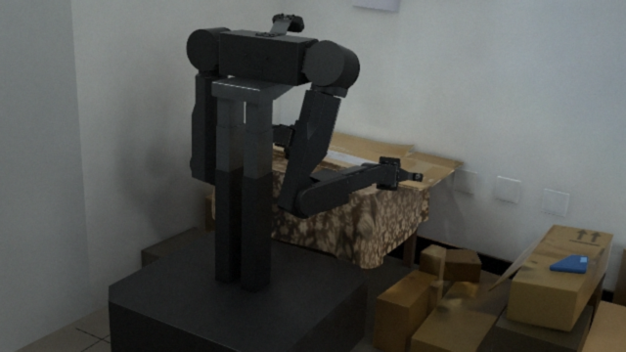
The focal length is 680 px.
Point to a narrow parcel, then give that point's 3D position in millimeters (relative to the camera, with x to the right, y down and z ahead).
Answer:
(435, 298), at (397, 397, 2191)

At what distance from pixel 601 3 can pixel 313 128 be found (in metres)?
1.061

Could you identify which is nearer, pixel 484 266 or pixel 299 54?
pixel 299 54

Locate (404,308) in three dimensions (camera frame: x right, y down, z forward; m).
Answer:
(0.278, 0.403, 2.063)

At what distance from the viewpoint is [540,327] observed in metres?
1.931

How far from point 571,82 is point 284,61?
1030 mm

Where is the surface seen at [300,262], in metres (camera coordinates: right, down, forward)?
(-0.039, 0.276, 2.163)

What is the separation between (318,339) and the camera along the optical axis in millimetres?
1845

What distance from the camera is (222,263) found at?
78.42 inches

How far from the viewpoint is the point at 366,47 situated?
8.650 ft

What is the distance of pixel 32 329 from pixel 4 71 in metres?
0.799

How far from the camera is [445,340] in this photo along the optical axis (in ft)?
6.611

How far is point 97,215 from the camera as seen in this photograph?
2.209 metres

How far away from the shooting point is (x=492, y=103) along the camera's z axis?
2.413 metres

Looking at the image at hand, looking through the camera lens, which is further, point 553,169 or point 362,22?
point 362,22

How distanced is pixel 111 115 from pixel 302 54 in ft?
2.383

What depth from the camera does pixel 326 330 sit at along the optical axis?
1878 millimetres

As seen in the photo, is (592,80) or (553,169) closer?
(592,80)
